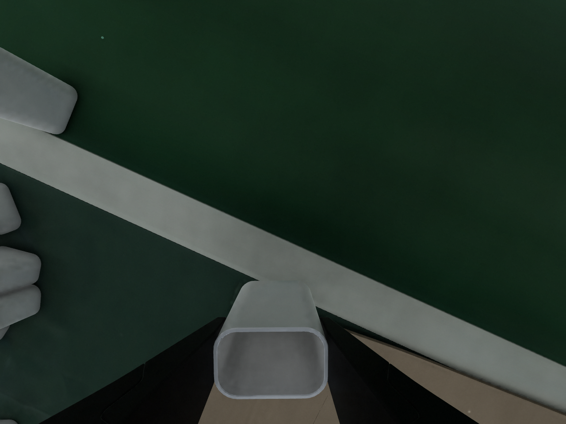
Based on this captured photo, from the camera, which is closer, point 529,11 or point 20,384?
point 529,11

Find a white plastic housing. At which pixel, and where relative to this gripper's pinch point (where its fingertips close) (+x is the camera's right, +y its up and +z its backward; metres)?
(254, 341), offset (-0.008, -0.013, -0.010)

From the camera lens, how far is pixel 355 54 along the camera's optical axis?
14.4 centimetres

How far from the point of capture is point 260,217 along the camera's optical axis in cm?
15.1

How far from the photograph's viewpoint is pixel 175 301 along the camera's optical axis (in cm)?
15.4

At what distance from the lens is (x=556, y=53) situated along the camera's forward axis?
0.460 ft

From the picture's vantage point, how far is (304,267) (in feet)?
0.492

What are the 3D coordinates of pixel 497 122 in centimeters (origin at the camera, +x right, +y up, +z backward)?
(16.9, 7.1, -14.3)

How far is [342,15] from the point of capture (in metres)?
0.143

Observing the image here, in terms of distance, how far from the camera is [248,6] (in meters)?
0.145

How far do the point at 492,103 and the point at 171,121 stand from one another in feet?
0.842

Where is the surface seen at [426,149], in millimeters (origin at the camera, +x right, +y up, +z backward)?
(115, 50, -146)

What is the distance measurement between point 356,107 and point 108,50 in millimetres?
208

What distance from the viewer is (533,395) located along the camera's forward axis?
0.149m

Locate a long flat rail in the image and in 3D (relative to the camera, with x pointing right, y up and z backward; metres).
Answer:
(535, 379), at (0.206, -0.137, -0.149)

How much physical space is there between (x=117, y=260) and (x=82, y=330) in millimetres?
70

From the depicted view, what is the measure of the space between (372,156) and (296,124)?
6.6cm
